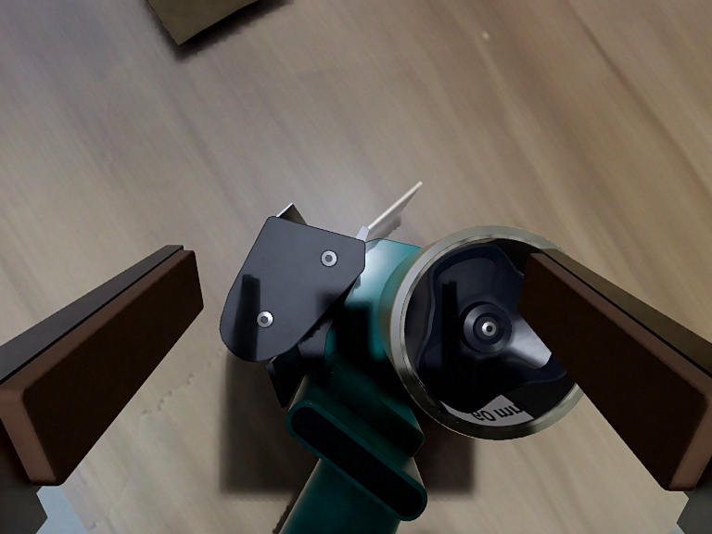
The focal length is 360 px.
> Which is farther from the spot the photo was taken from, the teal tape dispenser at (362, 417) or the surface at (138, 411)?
the surface at (138, 411)
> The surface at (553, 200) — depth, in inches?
around 8.8 inches
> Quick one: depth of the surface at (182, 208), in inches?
around 8.6 inches
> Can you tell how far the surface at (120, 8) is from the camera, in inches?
around 8.8 inches
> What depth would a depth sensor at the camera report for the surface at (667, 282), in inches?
around 8.8 inches
